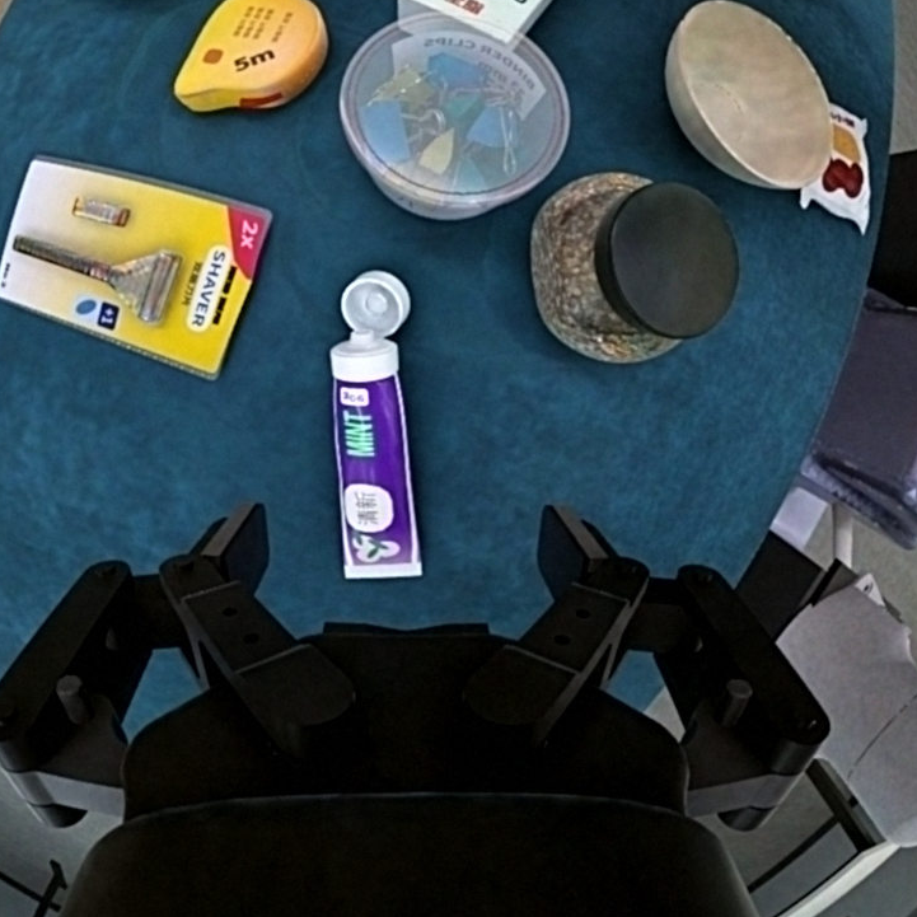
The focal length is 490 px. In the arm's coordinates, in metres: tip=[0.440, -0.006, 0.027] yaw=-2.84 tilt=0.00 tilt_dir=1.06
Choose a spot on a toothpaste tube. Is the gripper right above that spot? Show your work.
Toothpaste tube: at (383, 435)
Going straight down, the gripper lands at: (402, 440)
Error right in the image ~ -0.009 m
Error up in the image ~ 0.005 m
Image right, in the arm's axes = (cos(yaw), sin(yaw)) = (cos(-2.84), sin(-2.84)) = (-0.955, -0.297)
Image up, in the arm's axes = (-sin(yaw), cos(yaw)) = (0.297, -0.955)
Move = error right * image right + error up * image up = -0.009 * (-0.955, -0.297) + 0.005 * (0.297, -0.955) = (0.010, -0.002) m
Goal = tip + move = (0.440, -0.006) + (0.010, -0.002) = (0.450, -0.008) m
Distance to move = sqrt(0.010**2 + (-0.002)**2) = 0.010 m
Lined up (within 0.02 m)? 0.010 < 0.02, so yes
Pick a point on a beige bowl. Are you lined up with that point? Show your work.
Beige bowl: at (738, 94)
Going straight down, the gripper lands at: (402, 440)
Error right in the image ~ 0.216 m
Error up in the image ~ 0.228 m
Image right, in the arm's axes = (cos(yaw), sin(yaw)) = (cos(-2.84), sin(-2.84)) = (-0.955, -0.297)
Image up, in the arm's axes = (-sin(yaw), cos(yaw)) = (0.297, -0.955)
Move = error right * image right + error up * image up = 0.216 * (-0.955, -0.297) + 0.228 * (0.297, -0.955) = (-0.139, -0.282) m
Goal = tip + move = (0.440, -0.006) + (-0.139, -0.282) = (0.301, -0.288) m
Distance to move = sqrt((-0.139)**2 + (-0.282)**2) = 0.314 m
Lined up (within 0.02 m)? 0.314 >= 0.02, so no
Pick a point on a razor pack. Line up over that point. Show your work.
Razor pack: at (99, 238)
Going straight down, the gripper lands at: (402, 440)
Error right in the image ~ -0.180 m
Error up in the image ~ 0.118 m
Image right, in the arm's axes = (cos(yaw), sin(yaw)) = (cos(-2.84), sin(-2.84)) = (-0.955, -0.297)
Image up, in the arm's axes = (-sin(yaw), cos(yaw)) = (0.297, -0.955)
Move = error right * image right + error up * image up = -0.180 * (-0.955, -0.297) + 0.118 * (0.297, -0.955) = (0.207, -0.059) m
Goal = tip + move = (0.440, -0.006) + (0.207, -0.059) = (0.647, -0.065) m
Distance to move = sqrt(0.207**2 + (-0.059)**2) = 0.215 m
Lined up before the move (within 0.02 m)? 0.215 >= 0.02, so no
